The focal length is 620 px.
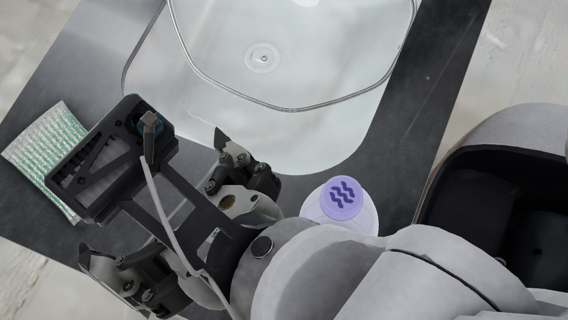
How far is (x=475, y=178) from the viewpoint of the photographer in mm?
1245

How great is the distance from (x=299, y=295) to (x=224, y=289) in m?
0.046

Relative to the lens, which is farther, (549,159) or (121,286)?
(549,159)

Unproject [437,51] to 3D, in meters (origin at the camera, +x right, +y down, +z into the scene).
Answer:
(0.185, -0.130, 0.747)

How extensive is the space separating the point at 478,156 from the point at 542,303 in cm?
93.6

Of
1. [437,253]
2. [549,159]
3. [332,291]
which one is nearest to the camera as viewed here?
[437,253]

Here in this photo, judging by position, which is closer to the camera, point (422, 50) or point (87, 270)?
point (87, 270)

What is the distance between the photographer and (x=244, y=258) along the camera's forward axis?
327 millimetres

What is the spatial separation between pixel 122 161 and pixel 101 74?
0.458m

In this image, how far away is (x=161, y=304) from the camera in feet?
1.278

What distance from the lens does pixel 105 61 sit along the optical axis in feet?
2.472

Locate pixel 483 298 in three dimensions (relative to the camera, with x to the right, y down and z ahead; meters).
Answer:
(0.083, 0.058, 0.259)

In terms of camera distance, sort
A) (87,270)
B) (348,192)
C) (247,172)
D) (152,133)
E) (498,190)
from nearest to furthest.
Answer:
(152,133)
(87,270)
(247,172)
(348,192)
(498,190)

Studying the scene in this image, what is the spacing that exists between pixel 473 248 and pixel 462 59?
0.518 metres

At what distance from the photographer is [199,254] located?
37.5 centimetres

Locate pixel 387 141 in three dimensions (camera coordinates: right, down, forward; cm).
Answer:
(11.7, -2.0, 70.3)

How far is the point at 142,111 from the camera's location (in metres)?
0.332

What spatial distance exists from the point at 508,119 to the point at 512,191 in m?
0.153

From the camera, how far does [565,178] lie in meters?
1.145

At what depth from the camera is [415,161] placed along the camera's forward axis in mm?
694

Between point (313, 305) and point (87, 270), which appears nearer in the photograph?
point (313, 305)

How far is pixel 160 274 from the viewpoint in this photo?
401mm

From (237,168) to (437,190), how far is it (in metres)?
0.857
